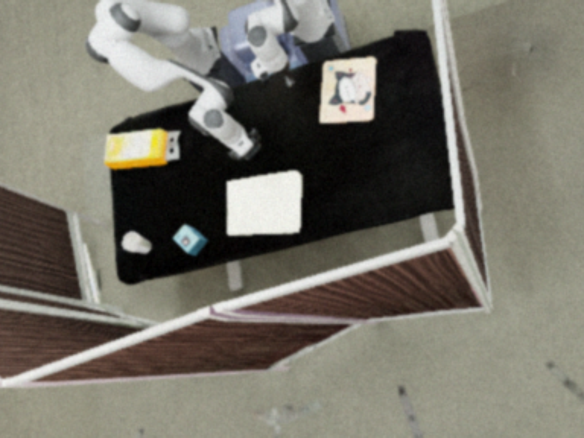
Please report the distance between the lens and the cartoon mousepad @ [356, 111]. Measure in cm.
229

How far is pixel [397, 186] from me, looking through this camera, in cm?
217

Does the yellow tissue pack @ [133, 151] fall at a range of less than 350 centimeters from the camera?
yes

